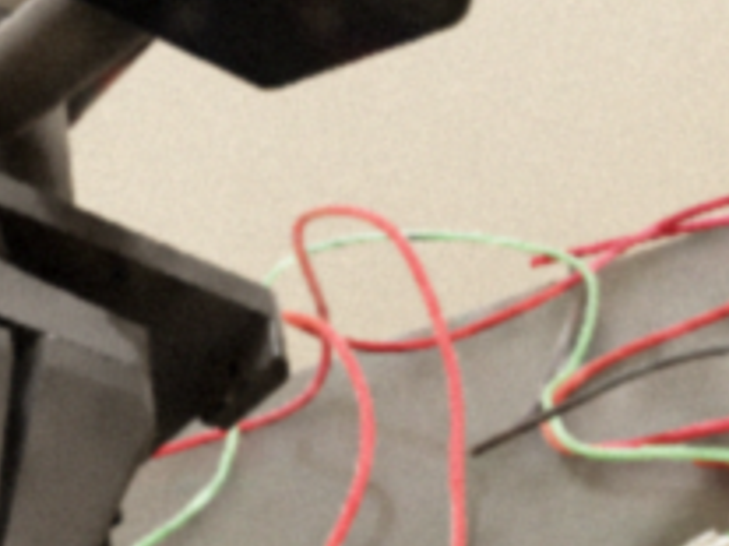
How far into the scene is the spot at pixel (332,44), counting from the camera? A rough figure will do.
approximately 0.27 m
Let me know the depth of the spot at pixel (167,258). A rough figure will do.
approximately 0.31 m
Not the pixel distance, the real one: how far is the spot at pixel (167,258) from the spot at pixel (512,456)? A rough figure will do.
approximately 0.43 m
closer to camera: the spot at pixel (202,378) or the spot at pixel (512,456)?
the spot at pixel (202,378)
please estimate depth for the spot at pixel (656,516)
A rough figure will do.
approximately 0.64 m
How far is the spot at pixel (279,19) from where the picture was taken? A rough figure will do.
approximately 0.26 m
